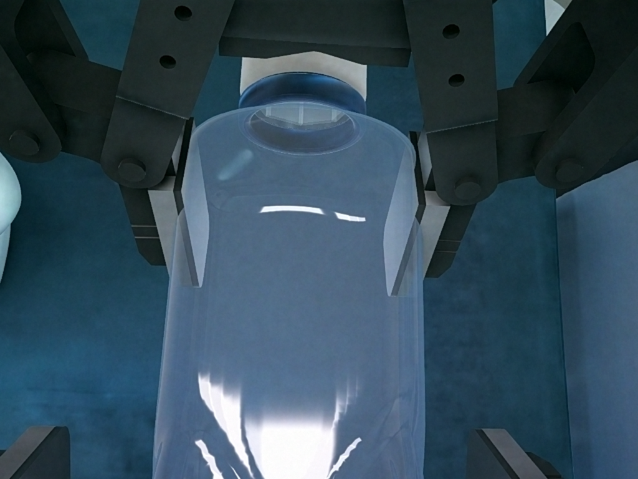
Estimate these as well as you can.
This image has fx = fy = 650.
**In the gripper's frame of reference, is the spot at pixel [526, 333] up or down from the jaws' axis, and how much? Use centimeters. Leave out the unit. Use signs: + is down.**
2.7

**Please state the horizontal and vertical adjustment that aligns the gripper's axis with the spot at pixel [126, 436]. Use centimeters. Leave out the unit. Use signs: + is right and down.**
-7.7, 7.1

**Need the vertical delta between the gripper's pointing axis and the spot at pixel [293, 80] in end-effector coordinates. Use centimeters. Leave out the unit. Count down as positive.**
-8.4

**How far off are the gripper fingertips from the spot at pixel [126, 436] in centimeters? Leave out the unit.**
21.1

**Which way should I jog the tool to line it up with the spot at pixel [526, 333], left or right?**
right

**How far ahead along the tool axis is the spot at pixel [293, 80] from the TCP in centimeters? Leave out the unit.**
1.2

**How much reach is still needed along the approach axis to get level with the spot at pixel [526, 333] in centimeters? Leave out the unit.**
20.9

